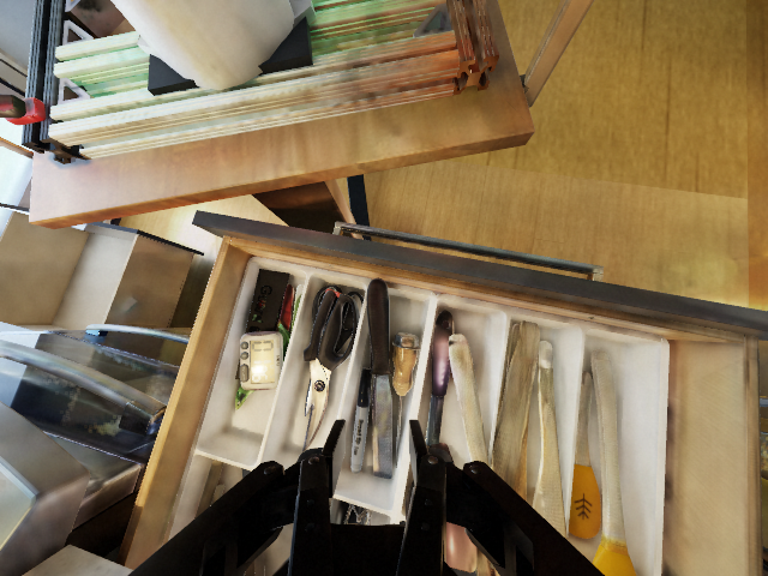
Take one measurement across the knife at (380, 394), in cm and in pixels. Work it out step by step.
Real size ≈ 28.1 cm
Opposite edges: (377, 277), (383, 477)
Size in the image = √((383 − 377)² + (477 − 277)²) = 200 px
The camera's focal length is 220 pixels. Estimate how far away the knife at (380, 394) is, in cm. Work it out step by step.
Distance = focal length × real size ÷ size in the image = 220 × 28.1 ÷ 200 = 30.9 cm
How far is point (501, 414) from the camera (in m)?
0.30
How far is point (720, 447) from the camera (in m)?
0.23
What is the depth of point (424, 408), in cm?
32.5
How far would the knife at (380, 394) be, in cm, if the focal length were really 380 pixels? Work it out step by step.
Distance = focal length × real size ÷ size in the image = 380 × 28.1 ÷ 200 = 53.4 cm
